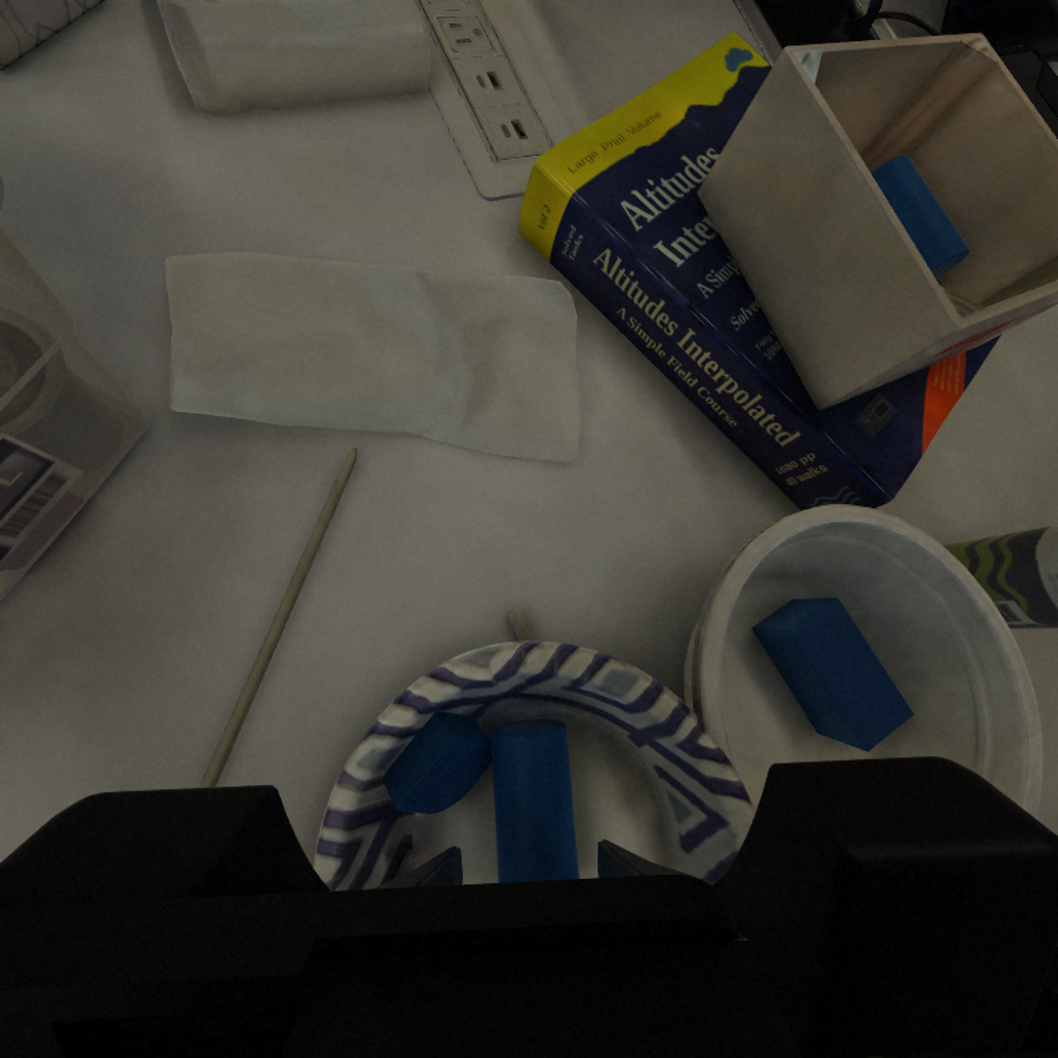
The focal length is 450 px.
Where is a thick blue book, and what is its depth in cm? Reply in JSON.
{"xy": [690, 291], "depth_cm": 22.0}
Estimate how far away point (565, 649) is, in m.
0.162
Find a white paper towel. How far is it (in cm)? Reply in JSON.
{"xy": [481, 362], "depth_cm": 22.8}
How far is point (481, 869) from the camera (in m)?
0.177
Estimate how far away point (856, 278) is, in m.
0.183
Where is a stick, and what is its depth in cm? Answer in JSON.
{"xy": [281, 615], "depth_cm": 18.6}
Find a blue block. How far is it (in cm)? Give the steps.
Pixel: (537, 812)
Edges: (494, 802), (572, 798)
Apparent span = sqrt((572 - 494)^2 + (802 - 798)^2) = 78 px
True span ≈ 2.8 cm
Distance = focal length * true span / apparent span = 450 * 2.8 / 78 = 16.2 cm
